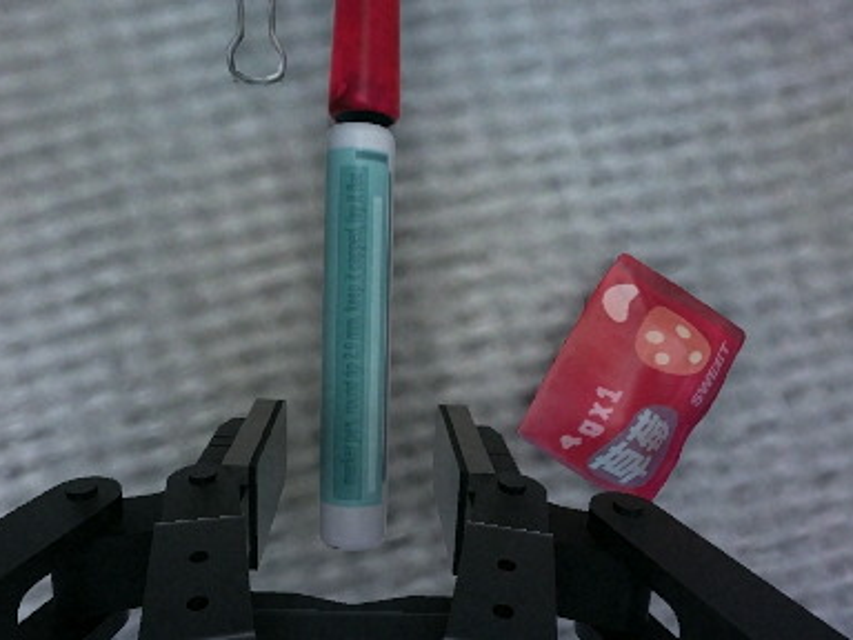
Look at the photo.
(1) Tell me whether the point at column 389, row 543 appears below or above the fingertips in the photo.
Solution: Below.
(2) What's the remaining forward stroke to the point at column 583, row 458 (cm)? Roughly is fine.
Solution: About 1 cm.
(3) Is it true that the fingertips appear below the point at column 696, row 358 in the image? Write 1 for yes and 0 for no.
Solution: 1.
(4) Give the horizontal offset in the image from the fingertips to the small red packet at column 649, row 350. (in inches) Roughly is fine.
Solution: Right 3 in.
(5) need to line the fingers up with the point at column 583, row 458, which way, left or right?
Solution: Right.
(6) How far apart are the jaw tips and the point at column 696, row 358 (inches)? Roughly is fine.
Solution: About 3 in.
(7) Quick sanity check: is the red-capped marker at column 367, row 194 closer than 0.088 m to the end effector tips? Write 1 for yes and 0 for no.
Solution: 1
